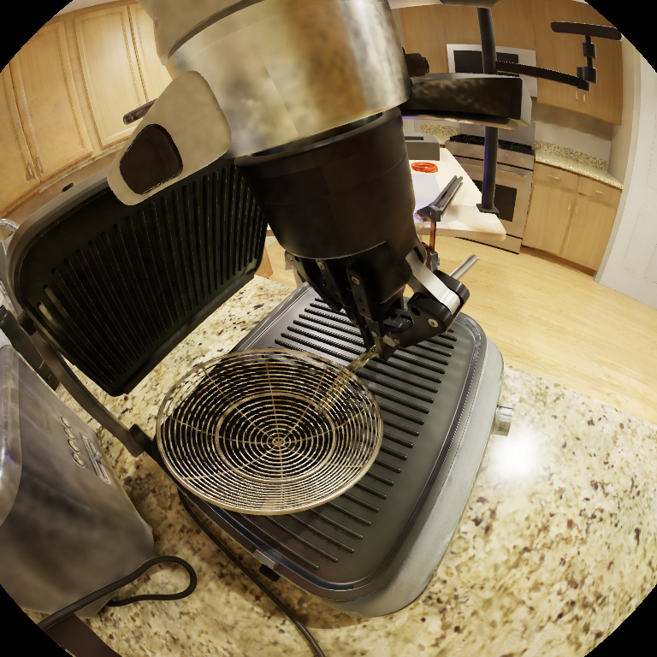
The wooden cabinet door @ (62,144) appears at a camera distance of 0.82 m.
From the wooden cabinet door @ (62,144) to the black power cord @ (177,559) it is 1.87 m.
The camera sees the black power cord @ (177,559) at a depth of 0.18 m.
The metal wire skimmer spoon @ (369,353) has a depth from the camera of 0.22 m.
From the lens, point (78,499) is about 0.14 m away.
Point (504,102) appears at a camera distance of 0.09 m.
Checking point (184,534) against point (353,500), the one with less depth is point (353,500).
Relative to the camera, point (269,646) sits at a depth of 0.13 m.
